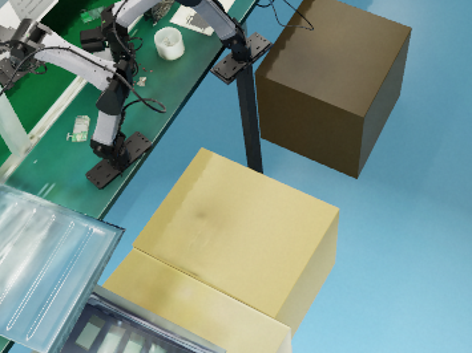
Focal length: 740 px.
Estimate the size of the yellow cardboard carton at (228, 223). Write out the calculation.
Physical size ≈ 65.5 cm
Edge pixels: (170, 190), (325, 279)
Apparent size = √((325 − 170)² + (279 − 190)²) = 179 px
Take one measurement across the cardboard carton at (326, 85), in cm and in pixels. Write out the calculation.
Physical size ≈ 65.3 cm
Edge pixels: (297, 153), (360, 8)
Apparent size = √((360 − 297)² + (153 − 8)²) = 158 px
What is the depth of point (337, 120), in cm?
275.5
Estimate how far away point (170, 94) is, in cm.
230.7
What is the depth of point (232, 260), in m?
2.337
